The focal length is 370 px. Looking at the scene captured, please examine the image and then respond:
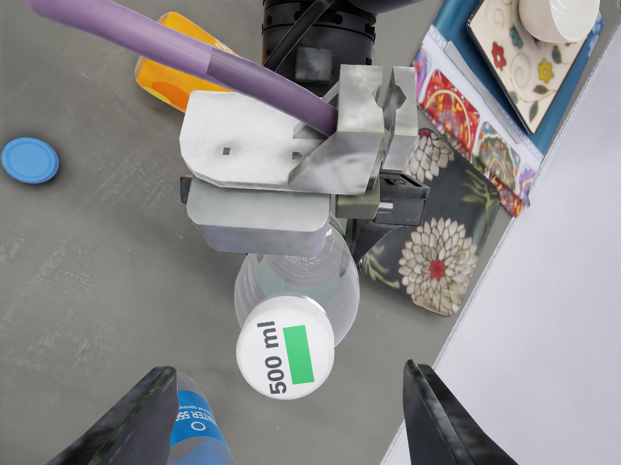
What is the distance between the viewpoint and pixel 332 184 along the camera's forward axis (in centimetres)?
10.2

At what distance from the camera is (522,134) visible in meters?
0.564

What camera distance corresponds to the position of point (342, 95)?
0.084 meters

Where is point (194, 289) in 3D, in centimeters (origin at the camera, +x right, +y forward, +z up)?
(-10.9, 35.0, -5.3)

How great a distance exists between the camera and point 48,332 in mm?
297

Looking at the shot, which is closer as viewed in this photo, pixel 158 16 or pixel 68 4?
pixel 68 4

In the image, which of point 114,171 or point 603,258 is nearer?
point 114,171

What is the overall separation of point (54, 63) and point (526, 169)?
1.995ft

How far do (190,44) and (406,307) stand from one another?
0.470 meters

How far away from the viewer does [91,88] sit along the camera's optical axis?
28.9 cm

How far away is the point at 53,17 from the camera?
7.0 cm

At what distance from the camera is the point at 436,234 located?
1.620 ft

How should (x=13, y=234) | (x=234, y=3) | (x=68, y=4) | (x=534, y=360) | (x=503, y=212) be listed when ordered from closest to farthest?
(x=68, y=4)
(x=13, y=234)
(x=234, y=3)
(x=534, y=360)
(x=503, y=212)

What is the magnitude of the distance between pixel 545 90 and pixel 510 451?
0.501 m

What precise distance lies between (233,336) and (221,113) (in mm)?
303

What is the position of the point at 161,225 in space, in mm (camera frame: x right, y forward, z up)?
(-131, 328, 6)

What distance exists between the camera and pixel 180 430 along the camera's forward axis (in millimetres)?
260
